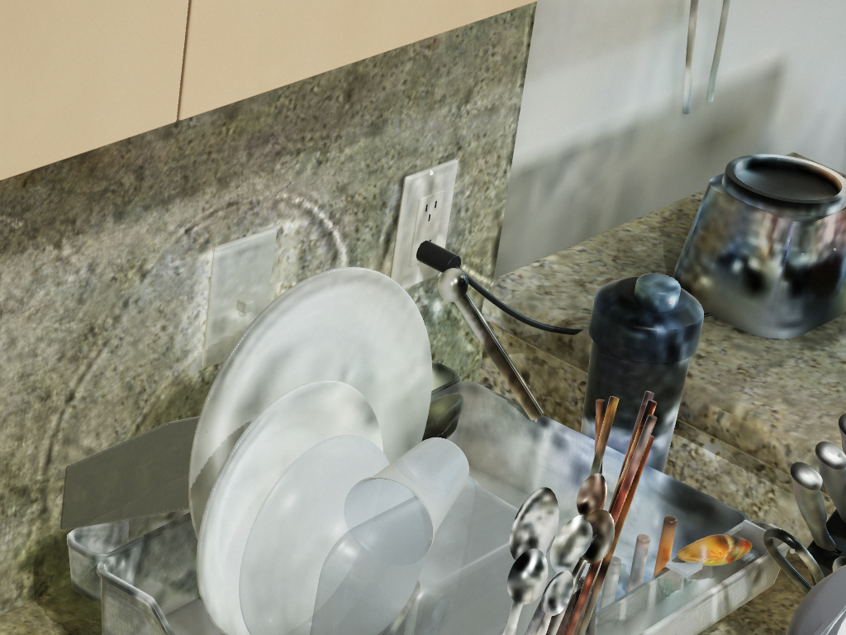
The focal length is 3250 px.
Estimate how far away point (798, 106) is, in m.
3.308
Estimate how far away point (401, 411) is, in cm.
263.6
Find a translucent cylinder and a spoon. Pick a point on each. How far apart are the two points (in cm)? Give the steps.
Translucent cylinder: pixel (407, 475), depth ≈ 235.6 cm
Spoon: pixel (599, 546), depth ≈ 239.7 cm
Difference in the image plane ≈ 15.1 cm
Depth difference = 239.7 - 235.6 = 4.1 cm
Straight-line distance = √(difference in the image plane² + depth difference²) = √(15.1² + 4.1²) = 15.6 cm
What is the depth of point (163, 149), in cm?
250.2
